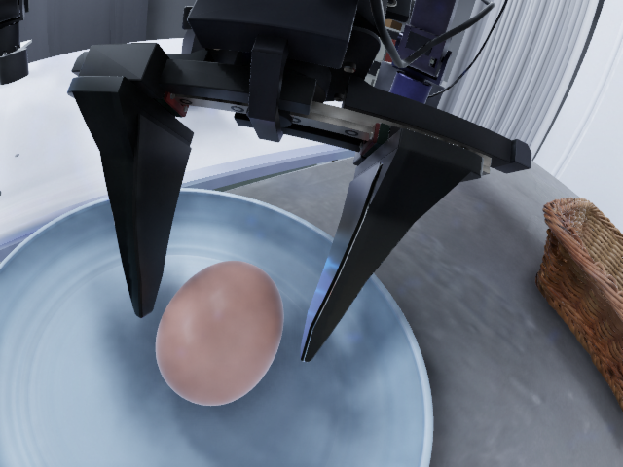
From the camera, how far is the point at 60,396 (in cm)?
7.8

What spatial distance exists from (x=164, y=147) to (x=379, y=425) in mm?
133

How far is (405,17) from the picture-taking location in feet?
0.257

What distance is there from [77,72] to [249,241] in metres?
0.121

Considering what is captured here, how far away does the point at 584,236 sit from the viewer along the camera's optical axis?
24.3 cm

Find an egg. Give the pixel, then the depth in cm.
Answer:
(240, 341), 8.3 cm

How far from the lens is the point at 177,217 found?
0.509 ft

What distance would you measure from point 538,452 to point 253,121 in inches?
8.22

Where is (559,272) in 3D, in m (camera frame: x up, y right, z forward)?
(-0.030, 0.187, 0.169)

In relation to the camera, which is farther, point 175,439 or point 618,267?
point 618,267

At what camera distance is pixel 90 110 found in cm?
6.8

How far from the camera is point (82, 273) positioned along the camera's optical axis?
12.1cm

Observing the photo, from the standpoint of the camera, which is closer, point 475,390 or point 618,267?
point 475,390

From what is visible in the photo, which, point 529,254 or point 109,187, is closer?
point 109,187

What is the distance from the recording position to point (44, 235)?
0.354 feet

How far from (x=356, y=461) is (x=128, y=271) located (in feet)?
0.352

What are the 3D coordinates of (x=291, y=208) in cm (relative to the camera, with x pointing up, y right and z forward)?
(1.7, -1.4, 20.7)

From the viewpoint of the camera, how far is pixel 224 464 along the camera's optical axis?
0.267ft
